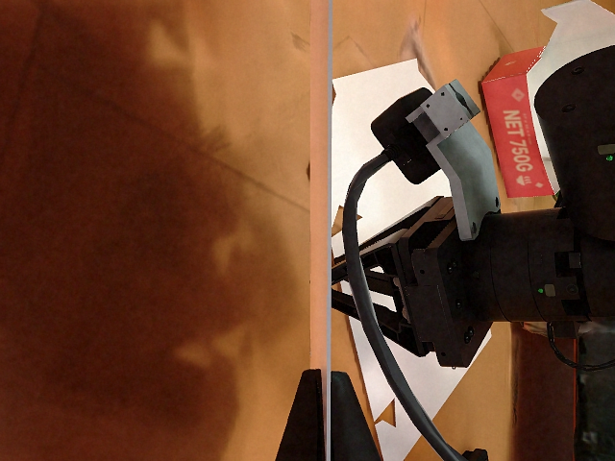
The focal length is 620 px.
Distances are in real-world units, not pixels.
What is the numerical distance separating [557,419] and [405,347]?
77.4 cm

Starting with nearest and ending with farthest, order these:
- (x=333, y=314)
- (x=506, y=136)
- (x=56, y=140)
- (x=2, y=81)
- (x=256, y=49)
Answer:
(x=2, y=81) < (x=56, y=140) < (x=256, y=49) < (x=333, y=314) < (x=506, y=136)

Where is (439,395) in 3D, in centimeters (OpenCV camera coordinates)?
(13.8, 17.2, 65.1)

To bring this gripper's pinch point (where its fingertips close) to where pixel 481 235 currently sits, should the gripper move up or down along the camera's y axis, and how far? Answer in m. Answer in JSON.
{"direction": "up", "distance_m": 0.028}

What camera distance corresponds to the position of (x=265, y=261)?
449 millimetres

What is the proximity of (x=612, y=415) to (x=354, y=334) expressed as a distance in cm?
40.2

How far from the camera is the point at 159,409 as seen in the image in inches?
14.35

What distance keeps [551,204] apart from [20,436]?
93.3 centimetres

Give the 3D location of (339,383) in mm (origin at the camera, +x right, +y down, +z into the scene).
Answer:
(6, 26, 107)

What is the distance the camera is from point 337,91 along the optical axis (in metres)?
0.53

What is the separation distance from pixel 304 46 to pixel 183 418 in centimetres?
30.2

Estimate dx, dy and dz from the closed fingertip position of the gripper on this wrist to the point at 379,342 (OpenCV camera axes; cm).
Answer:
(2.2, 0.8, 10.0)

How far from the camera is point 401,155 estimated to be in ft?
0.99

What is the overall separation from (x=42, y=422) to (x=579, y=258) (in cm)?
26.8

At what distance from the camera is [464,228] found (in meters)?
0.30

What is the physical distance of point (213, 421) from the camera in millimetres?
398

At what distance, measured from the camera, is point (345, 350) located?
1.718 feet

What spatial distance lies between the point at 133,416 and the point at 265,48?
27.6 centimetres

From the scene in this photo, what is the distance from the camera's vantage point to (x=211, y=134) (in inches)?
16.32

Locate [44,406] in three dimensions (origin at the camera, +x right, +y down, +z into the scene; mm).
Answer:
(-130, 87, 309)

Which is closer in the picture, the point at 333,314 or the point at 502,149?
the point at 333,314

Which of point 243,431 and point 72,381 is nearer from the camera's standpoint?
point 72,381

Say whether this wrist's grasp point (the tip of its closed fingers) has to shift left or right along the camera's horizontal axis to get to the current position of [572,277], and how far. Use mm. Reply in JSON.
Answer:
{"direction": "right", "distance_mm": 118}

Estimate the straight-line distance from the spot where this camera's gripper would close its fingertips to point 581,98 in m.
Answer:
0.18

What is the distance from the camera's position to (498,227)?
31.1 centimetres

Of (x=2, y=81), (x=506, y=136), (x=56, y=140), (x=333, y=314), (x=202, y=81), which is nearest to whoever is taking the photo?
(x=2, y=81)
